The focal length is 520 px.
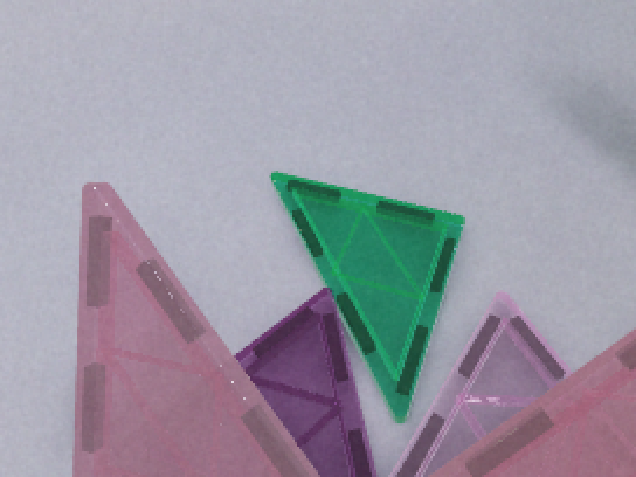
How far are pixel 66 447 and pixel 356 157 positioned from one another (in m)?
0.13

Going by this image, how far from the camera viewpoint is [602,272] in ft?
0.51

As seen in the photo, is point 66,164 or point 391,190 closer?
point 391,190

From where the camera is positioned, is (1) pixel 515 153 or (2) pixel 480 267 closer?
(2) pixel 480 267

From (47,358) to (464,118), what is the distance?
16.9 centimetres

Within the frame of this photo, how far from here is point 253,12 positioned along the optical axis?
0.28 metres

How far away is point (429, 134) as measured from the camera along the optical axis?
8.04 inches

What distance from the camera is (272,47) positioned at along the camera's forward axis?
0.26 meters

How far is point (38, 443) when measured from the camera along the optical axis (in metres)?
0.14

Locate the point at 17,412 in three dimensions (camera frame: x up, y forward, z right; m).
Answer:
(-0.045, 0.145, -0.077)

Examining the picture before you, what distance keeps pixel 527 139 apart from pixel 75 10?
0.824 feet

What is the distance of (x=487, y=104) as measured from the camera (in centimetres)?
21.4

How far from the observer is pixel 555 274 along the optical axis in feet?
0.51

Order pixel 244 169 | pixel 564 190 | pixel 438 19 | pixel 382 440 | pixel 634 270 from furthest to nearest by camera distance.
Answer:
1. pixel 438 19
2. pixel 244 169
3. pixel 564 190
4. pixel 634 270
5. pixel 382 440

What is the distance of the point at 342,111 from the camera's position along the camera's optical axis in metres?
0.22

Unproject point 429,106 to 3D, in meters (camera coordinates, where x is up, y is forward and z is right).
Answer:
(0.056, 0.216, 0.048)

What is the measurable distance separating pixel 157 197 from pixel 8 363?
6.9 cm

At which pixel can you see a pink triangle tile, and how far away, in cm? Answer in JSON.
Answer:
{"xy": [592, 468], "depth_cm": 10.0}
